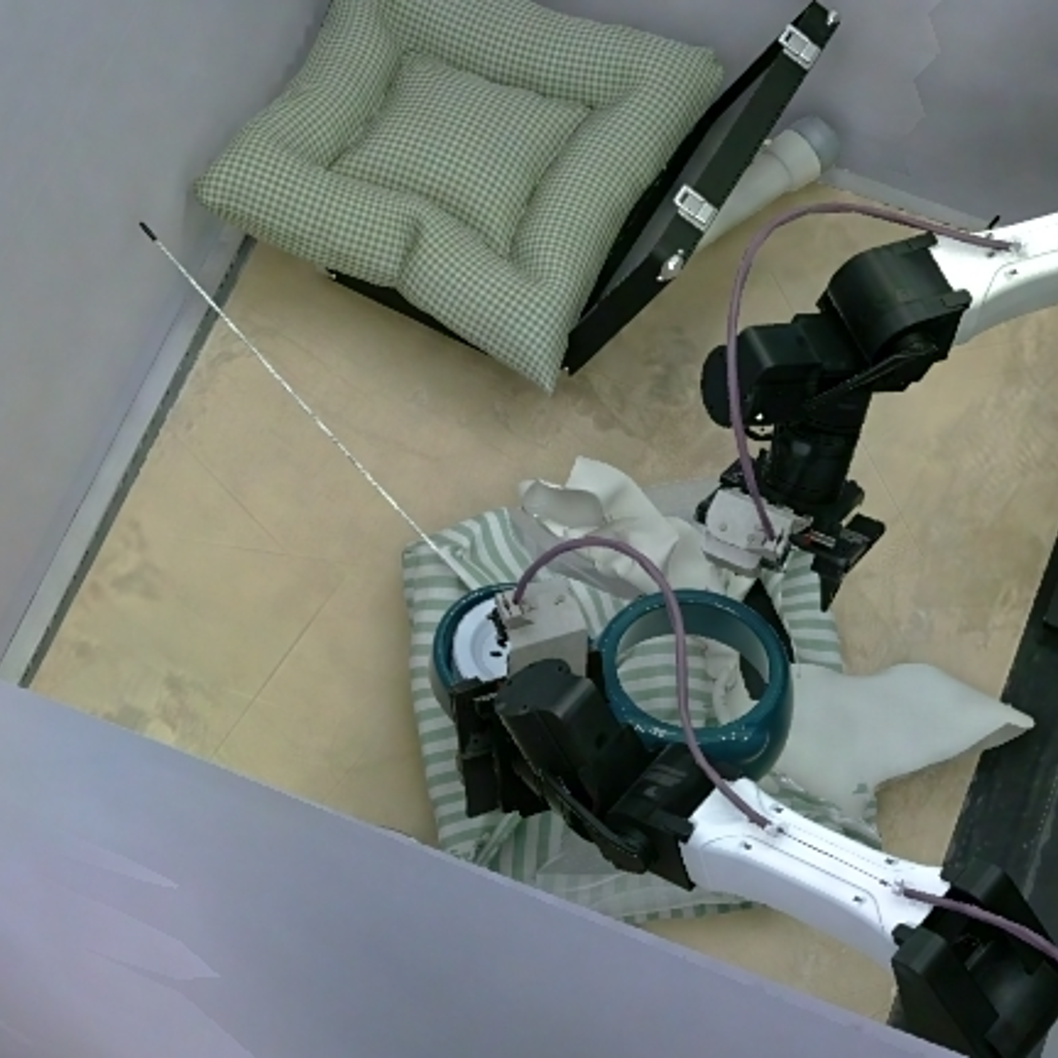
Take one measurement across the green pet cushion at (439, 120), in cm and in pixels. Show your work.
True size ≈ 29.9 cm
Edges: (311, 52), (625, 220)
Size in pixels = √((625 − 311)² + (220 − 52)²) = 356 px
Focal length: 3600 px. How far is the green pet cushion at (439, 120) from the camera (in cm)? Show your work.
Distance from the camera = focal length × true size ÷ size in pixels = 3600 × 29.9 ÷ 356 = 302.4 cm
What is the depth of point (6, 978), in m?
2.009
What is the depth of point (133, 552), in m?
2.837
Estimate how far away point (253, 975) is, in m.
1.877
